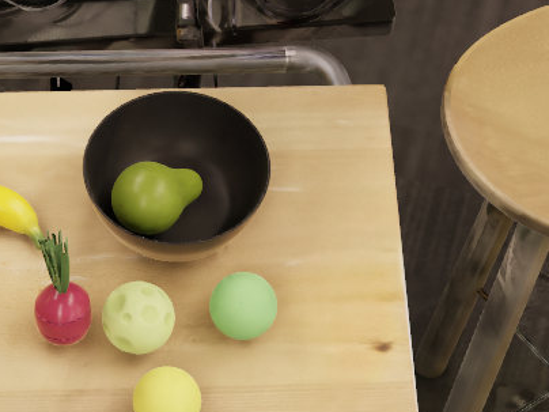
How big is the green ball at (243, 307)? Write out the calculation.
Physical size ≈ 6.0 cm
Edge pixels: (243, 271), (243, 339)
Size in the image = 339 - 271 = 68 px
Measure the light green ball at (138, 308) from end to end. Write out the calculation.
Physical size ≈ 6.5 cm
Edge pixels: (138, 281), (138, 354)
Size in the image = 354 - 281 = 73 px
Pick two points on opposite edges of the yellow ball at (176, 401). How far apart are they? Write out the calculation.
Physical size ≈ 5.9 cm
Edge pixels: (133, 401), (200, 401)
Size in the image = 200 - 133 = 67 px
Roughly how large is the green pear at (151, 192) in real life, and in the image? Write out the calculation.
Physical size ≈ 6.9 cm
Edge pixels: (123, 224), (174, 168)
Size in the image = √((174 - 123)² + (224 - 168)²) = 76 px
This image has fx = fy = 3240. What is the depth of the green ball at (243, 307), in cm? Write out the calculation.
Depth = focal length · physical size / size in the image = 3240 · 6.0 / 68 = 285.9 cm
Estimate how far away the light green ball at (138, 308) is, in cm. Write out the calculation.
Depth = focal length · physical size / size in the image = 3240 · 6.5 / 73 = 288.5 cm
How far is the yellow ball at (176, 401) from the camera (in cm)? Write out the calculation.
Depth = focal length · physical size / size in the image = 3240 · 5.9 / 67 = 285.3 cm
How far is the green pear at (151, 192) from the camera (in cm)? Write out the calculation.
Depth = focal length · physical size / size in the image = 3240 · 6.9 / 76 = 294.2 cm
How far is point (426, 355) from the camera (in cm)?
388.3
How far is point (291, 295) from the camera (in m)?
2.94
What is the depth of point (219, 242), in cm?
291.0
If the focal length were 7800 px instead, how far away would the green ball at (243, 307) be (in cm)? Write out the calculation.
Depth = focal length · physical size / size in the image = 7800 · 6.0 / 68 = 688.2 cm
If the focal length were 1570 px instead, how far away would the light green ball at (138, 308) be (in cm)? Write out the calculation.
Depth = focal length · physical size / size in the image = 1570 · 6.5 / 73 = 139.8 cm
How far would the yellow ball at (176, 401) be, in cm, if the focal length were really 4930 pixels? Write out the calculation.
Depth = focal length · physical size / size in the image = 4930 · 5.9 / 67 = 434.1 cm
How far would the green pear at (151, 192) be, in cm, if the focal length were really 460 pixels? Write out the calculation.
Depth = focal length · physical size / size in the image = 460 · 6.9 / 76 = 41.8 cm
